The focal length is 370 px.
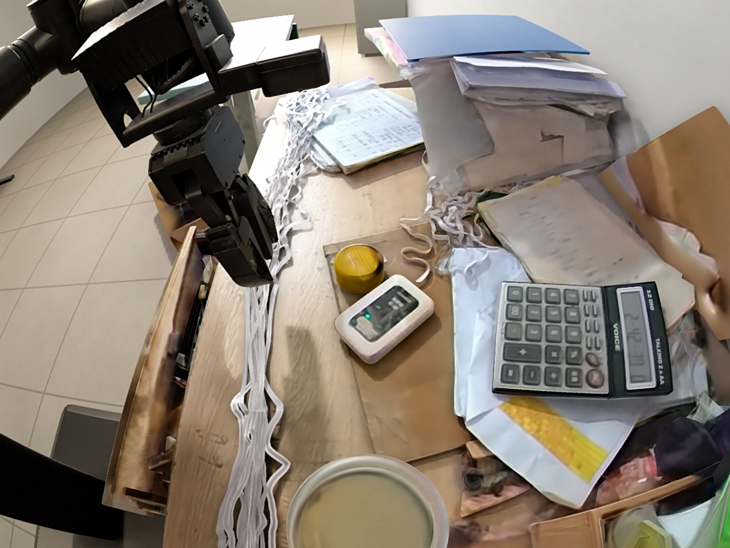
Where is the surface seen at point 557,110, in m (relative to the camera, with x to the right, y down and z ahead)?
(0.280, -0.238, 0.459)

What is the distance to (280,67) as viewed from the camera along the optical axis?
0.208 meters

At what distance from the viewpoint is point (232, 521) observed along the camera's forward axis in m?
0.264

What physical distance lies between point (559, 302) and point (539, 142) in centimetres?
27.2

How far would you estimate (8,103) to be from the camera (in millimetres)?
280

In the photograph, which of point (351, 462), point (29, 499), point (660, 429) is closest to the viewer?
point (351, 462)

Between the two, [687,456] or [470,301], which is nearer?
[687,456]

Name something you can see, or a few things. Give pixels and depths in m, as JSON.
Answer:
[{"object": "gray calculator", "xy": [589, 326], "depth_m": 0.327}, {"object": "white envelope", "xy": [520, 432], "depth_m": 0.290}]

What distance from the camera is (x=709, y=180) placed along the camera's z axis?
0.278 metres

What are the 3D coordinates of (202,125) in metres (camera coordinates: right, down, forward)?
(-0.122, -0.111, 0.248)

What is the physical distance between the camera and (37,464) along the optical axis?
449 millimetres

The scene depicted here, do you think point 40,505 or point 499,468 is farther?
point 40,505

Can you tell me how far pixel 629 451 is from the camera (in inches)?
10.45

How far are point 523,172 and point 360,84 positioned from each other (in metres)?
0.447

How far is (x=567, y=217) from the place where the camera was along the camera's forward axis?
0.450 m

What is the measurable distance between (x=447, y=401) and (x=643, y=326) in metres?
0.215

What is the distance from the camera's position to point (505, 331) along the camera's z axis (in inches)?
13.83

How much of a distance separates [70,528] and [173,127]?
2.716 ft
